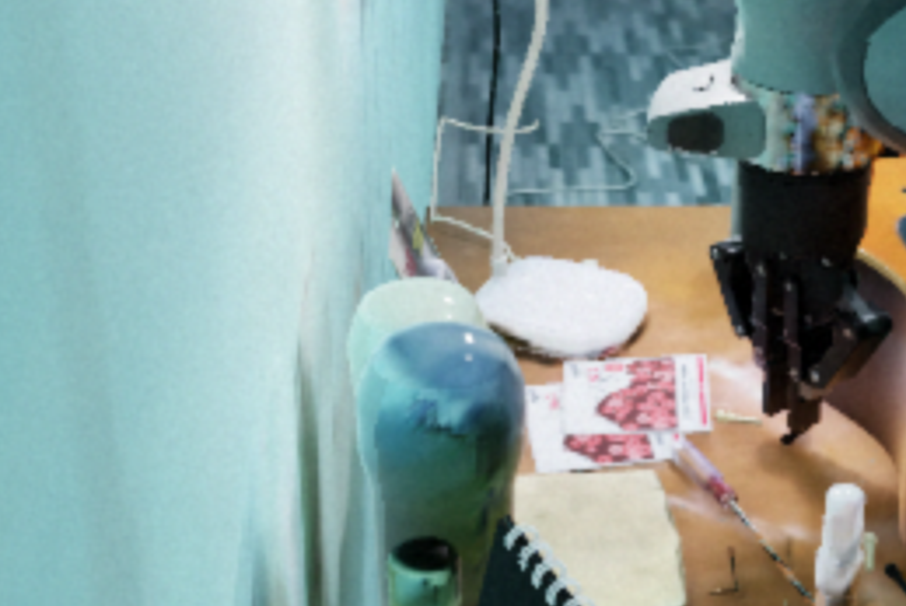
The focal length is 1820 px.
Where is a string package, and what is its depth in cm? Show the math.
Location: (603, 397)
Endpoints: (564, 394), (710, 394)
Size in the image = 710 - 564 = 146 px
Actual size: about 9.2 cm
Distance from the camera = focal length * actual size / size in the image = 1820 * 9.2 / 146 = 114.7 cm
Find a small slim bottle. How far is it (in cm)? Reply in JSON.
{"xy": [837, 597], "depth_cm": 89.8}
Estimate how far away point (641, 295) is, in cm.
122.3
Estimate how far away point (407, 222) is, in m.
1.05
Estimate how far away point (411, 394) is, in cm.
79.9
